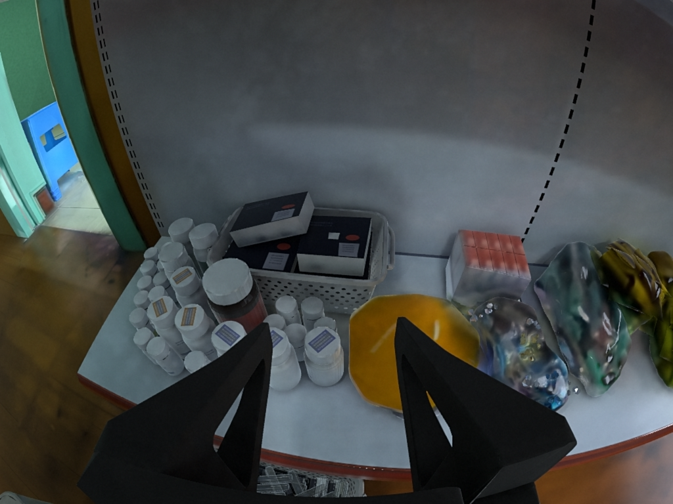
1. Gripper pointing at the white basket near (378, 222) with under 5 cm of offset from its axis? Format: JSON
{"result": false}
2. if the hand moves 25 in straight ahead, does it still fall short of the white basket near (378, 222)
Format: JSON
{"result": false}
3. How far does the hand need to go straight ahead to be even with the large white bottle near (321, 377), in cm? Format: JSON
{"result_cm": 13.3}
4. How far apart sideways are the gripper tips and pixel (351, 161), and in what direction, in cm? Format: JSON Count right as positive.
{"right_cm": 2.4}
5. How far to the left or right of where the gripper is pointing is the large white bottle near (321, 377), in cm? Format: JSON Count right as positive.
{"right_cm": -1.6}
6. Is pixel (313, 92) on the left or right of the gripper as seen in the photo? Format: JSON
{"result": "left"}
